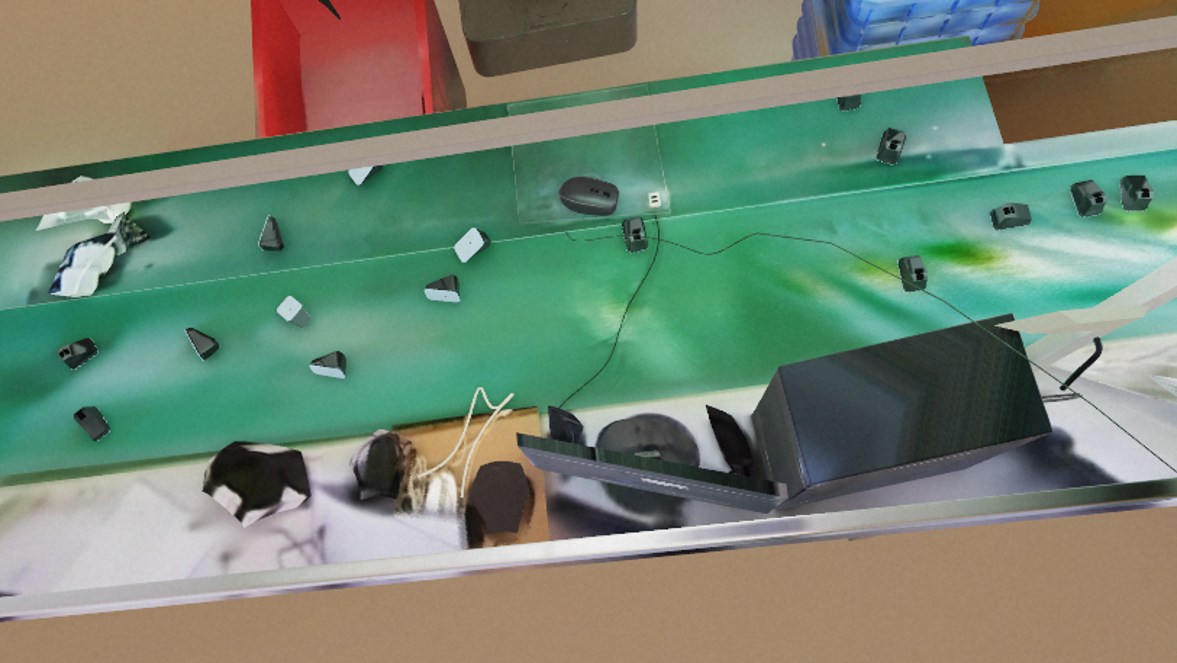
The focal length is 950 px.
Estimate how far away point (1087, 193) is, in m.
1.800
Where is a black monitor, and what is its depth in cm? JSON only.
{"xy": [671, 466], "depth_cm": 150.0}
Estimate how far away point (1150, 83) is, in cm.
225.1
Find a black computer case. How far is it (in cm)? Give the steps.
Pixel: (810, 424)
Opposite edges: (758, 444), (1036, 379)
Span in pixels = √((1036 − 758)² + (444 − 379)²) = 285 px
Real span ≈ 46.4 cm
Distance = focal length × real span / span in pixels = 950 × 46.4 / 285 = 154.7 cm
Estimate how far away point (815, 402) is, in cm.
142.1
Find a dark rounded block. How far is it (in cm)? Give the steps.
Pixel: (490, 496)
Opposite edges: (499, 461), (499, 532)
Span in pixels = 532 − 461 = 71 px
Real span ≈ 13.6 cm
Distance = focal length × real span / span in pixels = 950 × 13.6 / 71 = 182.0 cm
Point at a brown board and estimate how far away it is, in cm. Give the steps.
Pixel: (429, 441)
Opposite edges: (401, 486), (543, 474)
Span in pixels = √((543 − 401)² + (486 − 474)²) = 143 px
Real span ≈ 28.1 cm
Distance = focal length × real span / span in pixels = 950 × 28.1 / 143 = 186.7 cm
